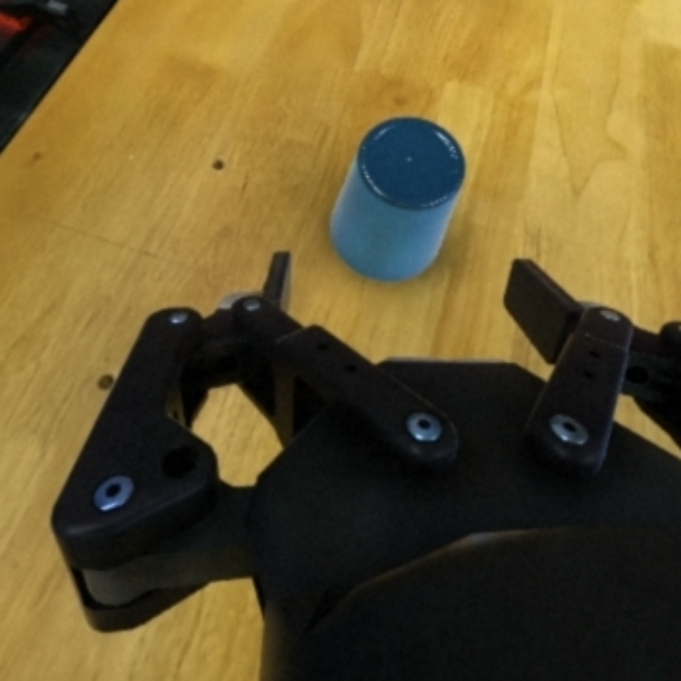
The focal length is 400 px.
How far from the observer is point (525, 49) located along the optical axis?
29.7cm

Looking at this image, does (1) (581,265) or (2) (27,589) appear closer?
(2) (27,589)

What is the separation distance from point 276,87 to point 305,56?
1.61 inches

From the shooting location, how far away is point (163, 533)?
0.231 ft

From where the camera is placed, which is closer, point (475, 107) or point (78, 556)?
point (78, 556)

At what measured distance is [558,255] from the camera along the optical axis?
0.273 meters

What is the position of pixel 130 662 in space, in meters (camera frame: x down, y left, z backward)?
(0.141, 0.100, -0.232)

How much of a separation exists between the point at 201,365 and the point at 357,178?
12.8 cm

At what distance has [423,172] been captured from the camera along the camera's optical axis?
18.4cm

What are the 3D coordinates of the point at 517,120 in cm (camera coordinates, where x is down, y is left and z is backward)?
(-18.0, -14.2, -28.6)

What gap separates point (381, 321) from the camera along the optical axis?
26.0 cm

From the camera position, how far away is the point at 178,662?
0.234 m

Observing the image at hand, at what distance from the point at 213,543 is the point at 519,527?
0.047 m

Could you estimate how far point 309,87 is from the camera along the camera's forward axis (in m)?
0.279

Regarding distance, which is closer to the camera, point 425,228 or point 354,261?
point 425,228

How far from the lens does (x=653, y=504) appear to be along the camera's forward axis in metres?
0.075

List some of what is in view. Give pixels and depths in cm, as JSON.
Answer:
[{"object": "blue cup", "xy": [427, 182], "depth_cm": 18.4}]

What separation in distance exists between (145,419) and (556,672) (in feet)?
0.219
